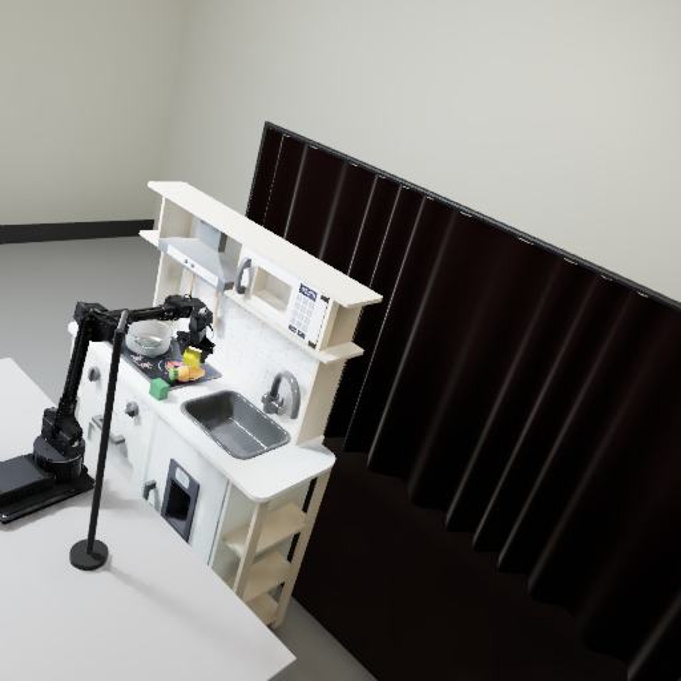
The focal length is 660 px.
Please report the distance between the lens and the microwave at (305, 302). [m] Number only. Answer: 1.42
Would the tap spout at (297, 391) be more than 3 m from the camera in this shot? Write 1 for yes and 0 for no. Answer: 0
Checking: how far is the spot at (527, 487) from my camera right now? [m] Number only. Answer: 2.13
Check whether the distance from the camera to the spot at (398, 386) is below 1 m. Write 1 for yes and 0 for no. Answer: 0
